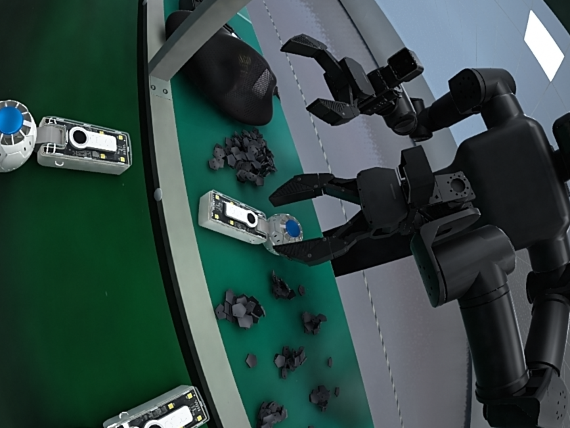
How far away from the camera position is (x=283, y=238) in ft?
1.41

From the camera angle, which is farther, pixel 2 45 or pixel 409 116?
pixel 409 116

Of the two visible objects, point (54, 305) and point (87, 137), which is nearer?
point (54, 305)

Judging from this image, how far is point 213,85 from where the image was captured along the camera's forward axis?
0.41 m

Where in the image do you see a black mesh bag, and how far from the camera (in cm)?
[230,73], 41.6 cm

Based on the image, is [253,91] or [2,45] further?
[253,91]

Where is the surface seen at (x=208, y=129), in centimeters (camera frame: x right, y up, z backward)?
(-12.1, 13.4, -44.6)

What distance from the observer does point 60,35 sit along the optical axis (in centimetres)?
26.5

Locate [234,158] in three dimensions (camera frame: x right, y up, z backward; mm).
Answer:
(-79, 87, -449)

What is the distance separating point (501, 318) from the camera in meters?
0.28

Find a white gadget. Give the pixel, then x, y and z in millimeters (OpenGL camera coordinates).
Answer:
[13, 118], at (-228, 81, -165)

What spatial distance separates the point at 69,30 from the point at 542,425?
2.640ft

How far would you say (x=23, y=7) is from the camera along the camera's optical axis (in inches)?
8.44

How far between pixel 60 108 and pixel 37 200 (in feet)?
0.38

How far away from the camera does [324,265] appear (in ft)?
1.98

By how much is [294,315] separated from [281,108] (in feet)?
1.61

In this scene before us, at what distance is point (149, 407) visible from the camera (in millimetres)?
216

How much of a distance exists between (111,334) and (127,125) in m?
0.25

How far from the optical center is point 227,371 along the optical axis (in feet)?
1.04
